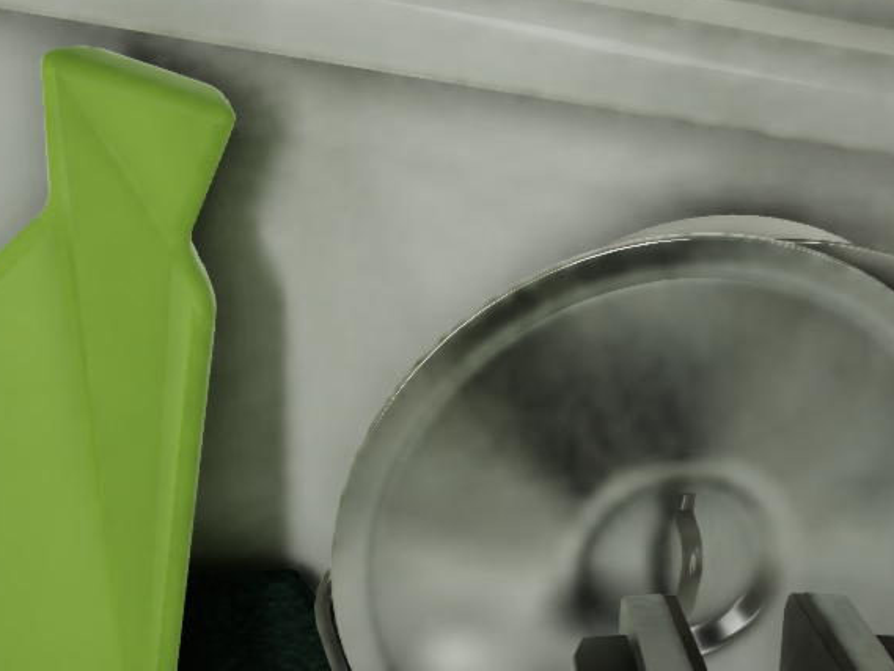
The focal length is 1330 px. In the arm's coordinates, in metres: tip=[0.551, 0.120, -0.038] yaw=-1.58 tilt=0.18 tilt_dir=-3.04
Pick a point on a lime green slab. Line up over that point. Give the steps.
Lime green slab: at (27, 475)
Where the gripper would land: (693, 579)
Error right in the picture ≈ -0.097 m
Error up in the picture ≈ 0.007 m
Picture right, in the arm's axes = (cos(yaw), sin(yaw)) = (cos(-1.58), sin(-1.58)) = (-0.009, -1.000)
Picture up, in the arm's axes = (-sin(yaw), cos(yaw)) = (1.000, -0.009)
Move = error right × picture right + error up × picture up = -0.097 × (-0.009, -1.000) + 0.007 × (1.000, -0.009) = (0.008, 0.097) m
New position = tip + move = (0.551, 0.120) + (0.008, 0.097) = (0.559, 0.217) m
Length of the move = √(0.008² + 0.097²) = 0.097 m
Lined up before the move (within 0.02 m)? 0.097 ≥ 0.02, so no
